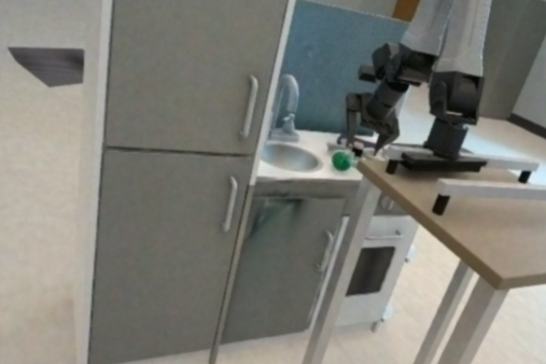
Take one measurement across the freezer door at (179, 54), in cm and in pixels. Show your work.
Real size ≈ 25.9 cm
Edges: (109, 49), (273, 61)
Size in pixels = √((273 - 109)² + (61 - 49)²) = 164 px
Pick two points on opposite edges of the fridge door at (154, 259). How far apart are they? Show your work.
Real size ≈ 26.0 cm
Edges: (96, 256), (230, 265)
Size in pixels = √((230 - 96)² + (265 - 256)²) = 134 px
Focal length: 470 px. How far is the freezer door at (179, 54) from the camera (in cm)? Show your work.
Distance from the camera = focal length · real size / size in pixels = 470 · 25.9 / 164 = 74.2 cm
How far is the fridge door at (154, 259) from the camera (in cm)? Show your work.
Distance from the camera = focal length · real size / size in pixels = 470 · 26.0 / 134 = 91.2 cm
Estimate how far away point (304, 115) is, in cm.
126.2
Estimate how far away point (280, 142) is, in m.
1.134
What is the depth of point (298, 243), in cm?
105.0
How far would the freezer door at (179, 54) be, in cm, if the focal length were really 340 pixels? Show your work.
Distance from the camera = focal length · real size / size in pixels = 340 · 25.9 / 164 = 53.7 cm
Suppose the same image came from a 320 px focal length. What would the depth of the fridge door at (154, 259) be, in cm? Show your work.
Distance from the camera = focal length · real size / size in pixels = 320 · 26.0 / 134 = 62.1 cm
